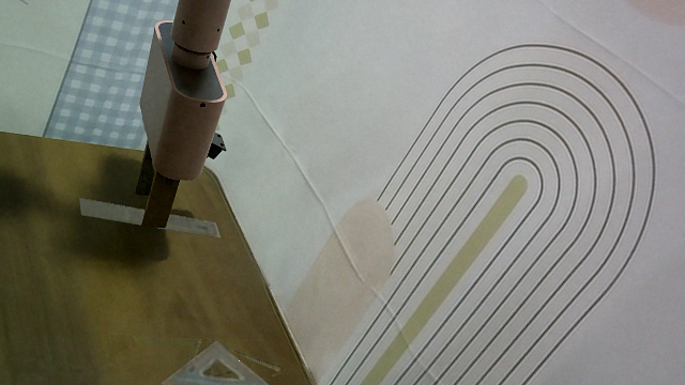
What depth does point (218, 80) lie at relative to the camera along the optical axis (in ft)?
2.500

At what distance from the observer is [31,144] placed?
0.895 m

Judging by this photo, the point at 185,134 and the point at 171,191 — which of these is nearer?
the point at 185,134

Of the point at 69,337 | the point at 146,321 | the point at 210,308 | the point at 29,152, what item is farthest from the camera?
the point at 29,152

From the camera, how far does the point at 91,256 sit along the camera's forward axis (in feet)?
2.627

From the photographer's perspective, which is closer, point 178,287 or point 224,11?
point 224,11

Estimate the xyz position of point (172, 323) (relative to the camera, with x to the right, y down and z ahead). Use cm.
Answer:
(-16.7, 12.9, 78.0)

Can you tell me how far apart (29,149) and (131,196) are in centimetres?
12.2

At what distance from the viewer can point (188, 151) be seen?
0.754 meters

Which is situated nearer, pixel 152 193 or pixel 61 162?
pixel 152 193

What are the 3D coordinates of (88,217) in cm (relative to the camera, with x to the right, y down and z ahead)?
(-27.1, 2.7, 84.4)

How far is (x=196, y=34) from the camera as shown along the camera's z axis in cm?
73.7

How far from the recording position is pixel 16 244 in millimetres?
765

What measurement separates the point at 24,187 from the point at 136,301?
0.181 m

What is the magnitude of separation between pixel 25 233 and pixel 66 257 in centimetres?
4.7

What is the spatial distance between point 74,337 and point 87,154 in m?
0.286

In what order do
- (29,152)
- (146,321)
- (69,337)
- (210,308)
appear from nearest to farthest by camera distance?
(69,337) → (146,321) → (210,308) → (29,152)

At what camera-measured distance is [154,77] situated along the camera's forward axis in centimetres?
79.2

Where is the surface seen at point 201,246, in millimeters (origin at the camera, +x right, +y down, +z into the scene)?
(-159, 61, 895)

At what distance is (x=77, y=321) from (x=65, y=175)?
21.6 cm

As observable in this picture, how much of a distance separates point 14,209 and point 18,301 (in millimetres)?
127

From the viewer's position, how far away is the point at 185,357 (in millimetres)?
753

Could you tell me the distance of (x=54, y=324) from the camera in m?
0.711
